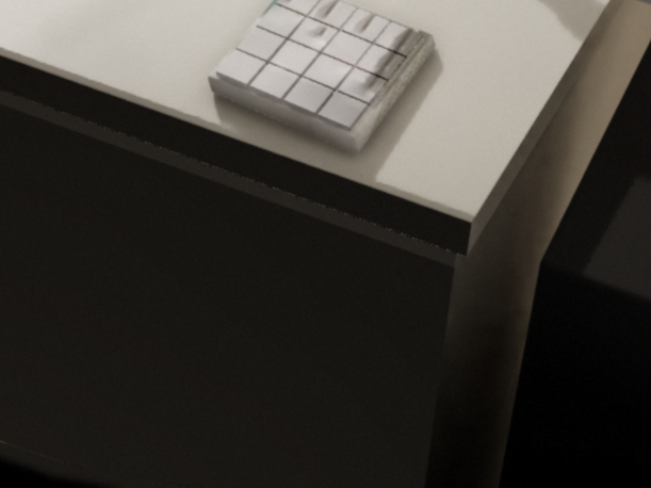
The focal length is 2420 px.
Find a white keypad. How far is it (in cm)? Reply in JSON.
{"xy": [312, 57], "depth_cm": 139.8}
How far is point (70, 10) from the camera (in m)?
1.440
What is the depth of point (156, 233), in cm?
146.2
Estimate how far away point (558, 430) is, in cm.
148.8
